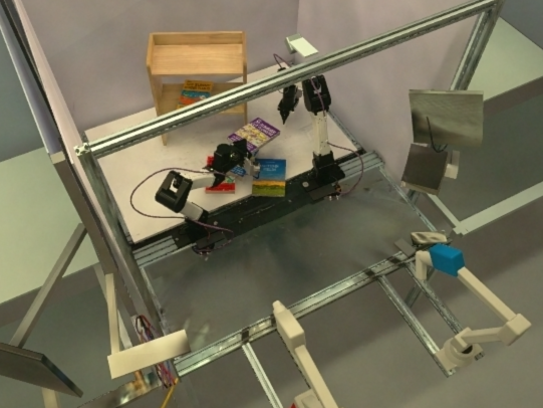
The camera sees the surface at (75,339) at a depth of 1.8 m.
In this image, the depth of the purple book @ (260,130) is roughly 2.2 m.
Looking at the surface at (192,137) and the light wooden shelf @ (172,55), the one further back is the surface at (192,137).
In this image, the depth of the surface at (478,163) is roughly 2.4 m.
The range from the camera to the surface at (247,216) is 2.2 m.
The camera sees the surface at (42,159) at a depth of 2.3 m.
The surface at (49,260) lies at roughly 2.0 m from the camera.
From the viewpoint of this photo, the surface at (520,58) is 2.8 m away.
